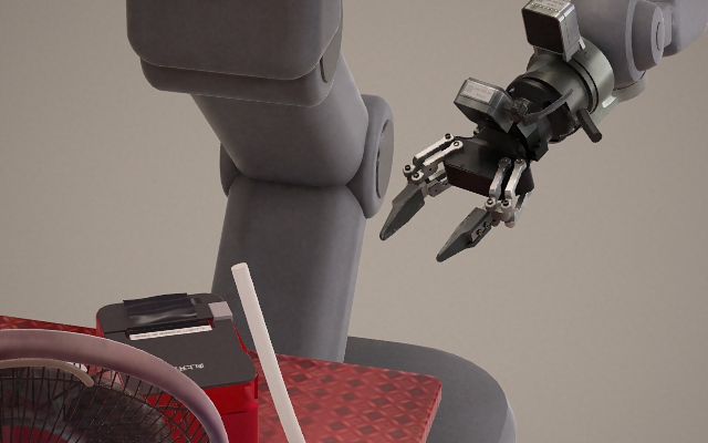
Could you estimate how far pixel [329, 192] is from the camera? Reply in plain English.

The camera depth at pixel [329, 192] is 2.89 m.

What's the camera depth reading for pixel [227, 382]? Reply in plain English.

Pixel [227, 382] is at a depth of 1.97 m.

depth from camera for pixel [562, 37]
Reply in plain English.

From the lens, pixel [562, 37] is about 2.05 m away.

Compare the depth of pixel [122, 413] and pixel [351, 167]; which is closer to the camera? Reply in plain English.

Of pixel [122, 413] and pixel [351, 167], nearest the camera position is pixel [122, 413].

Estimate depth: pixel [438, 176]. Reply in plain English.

Relative to the camera, pixel [438, 176] sits at a depth of 2.08 m.

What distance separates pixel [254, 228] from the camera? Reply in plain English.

Measured from the camera, pixel [254, 228] is 2.89 m away.

